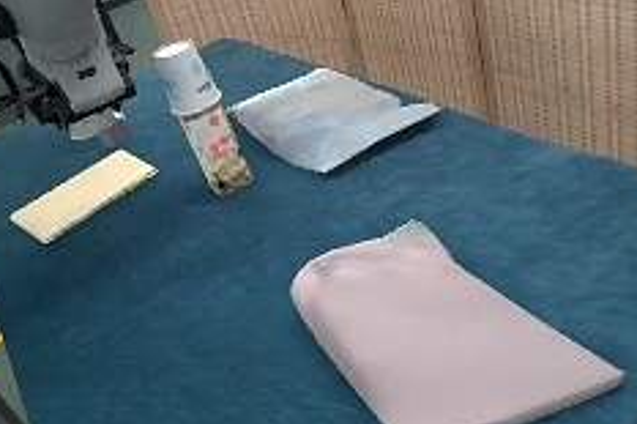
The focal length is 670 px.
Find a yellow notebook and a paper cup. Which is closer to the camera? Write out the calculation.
Yellow notebook: pixel (58, 201), depth: about 108.8 cm
Paper cup: pixel (184, 83), depth: about 87.9 cm
Compare the depths: 87.9 < 108.8
Closer: paper cup
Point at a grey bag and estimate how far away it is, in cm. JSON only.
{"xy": [321, 132], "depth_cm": 98.4}
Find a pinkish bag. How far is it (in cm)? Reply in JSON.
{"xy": [397, 307], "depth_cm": 60.4}
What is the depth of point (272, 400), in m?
0.626
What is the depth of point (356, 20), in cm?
183.0
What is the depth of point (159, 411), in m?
0.651
